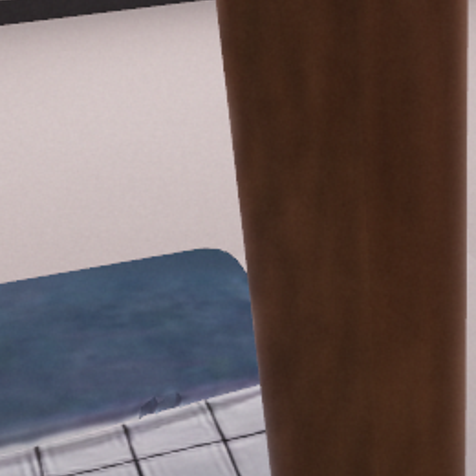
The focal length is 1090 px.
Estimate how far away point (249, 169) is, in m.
0.108
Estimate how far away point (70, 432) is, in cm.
48.9
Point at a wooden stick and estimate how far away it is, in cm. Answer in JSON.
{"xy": [390, 268], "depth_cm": 11.0}
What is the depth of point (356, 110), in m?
0.100
